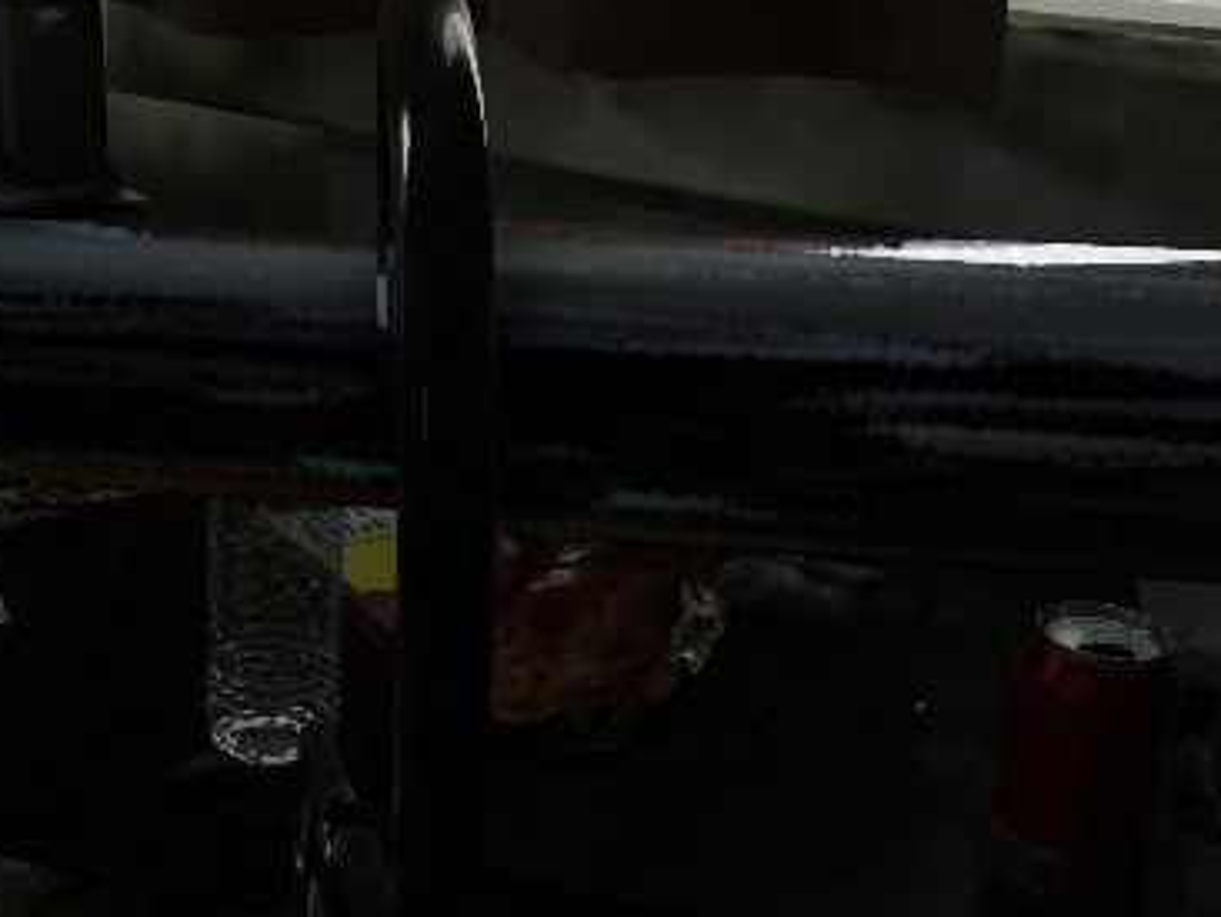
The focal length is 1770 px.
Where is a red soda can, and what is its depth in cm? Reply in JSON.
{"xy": [1042, 808], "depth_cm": 74.7}
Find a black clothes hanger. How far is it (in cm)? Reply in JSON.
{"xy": [445, 641], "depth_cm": 10.8}
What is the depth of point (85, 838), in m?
0.85
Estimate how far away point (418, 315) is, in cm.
10.5
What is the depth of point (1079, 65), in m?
1.21
